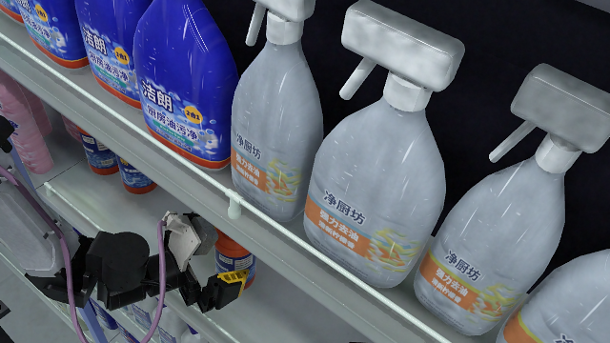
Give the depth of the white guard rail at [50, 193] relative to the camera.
From where the picture was taken, the white guard rail at [50, 193] is about 89.4 centimetres away.

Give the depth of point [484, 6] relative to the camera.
From where the picture was taken, point [484, 6] is about 40.5 centimetres away.

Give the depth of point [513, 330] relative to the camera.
From where the picture was taken, point [513, 330] is about 37.6 centimetres away.

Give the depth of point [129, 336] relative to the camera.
From where the picture was taken, point [129, 336] is about 127.2 centimetres away.

